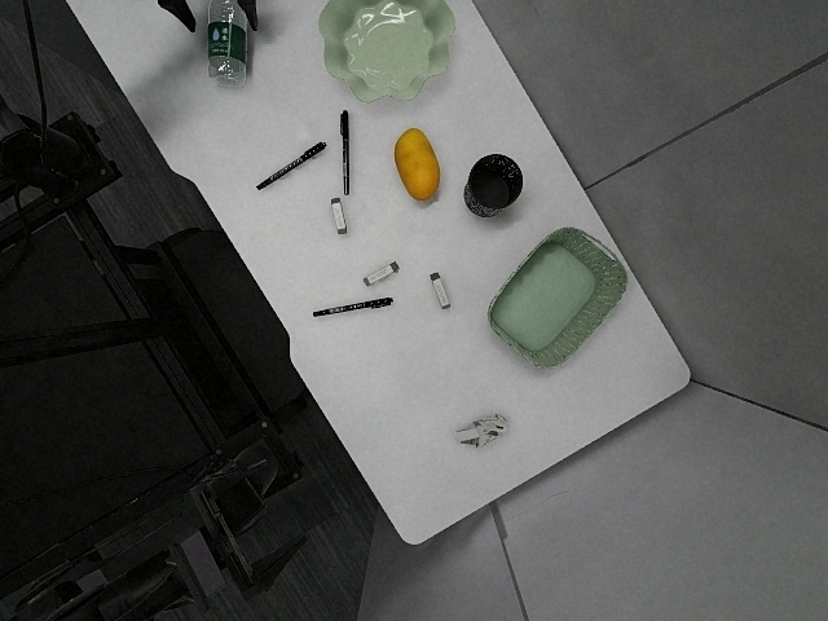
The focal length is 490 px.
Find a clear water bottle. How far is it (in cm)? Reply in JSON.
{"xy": [224, 29], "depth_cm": 77.7}
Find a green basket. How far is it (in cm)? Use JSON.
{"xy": [525, 311], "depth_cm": 85.0}
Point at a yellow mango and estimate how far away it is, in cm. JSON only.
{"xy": [414, 175], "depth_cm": 79.1}
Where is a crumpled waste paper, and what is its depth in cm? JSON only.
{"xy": [479, 439], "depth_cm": 84.7}
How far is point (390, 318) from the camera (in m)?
0.856
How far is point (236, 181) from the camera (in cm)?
84.8
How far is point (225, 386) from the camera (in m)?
1.343
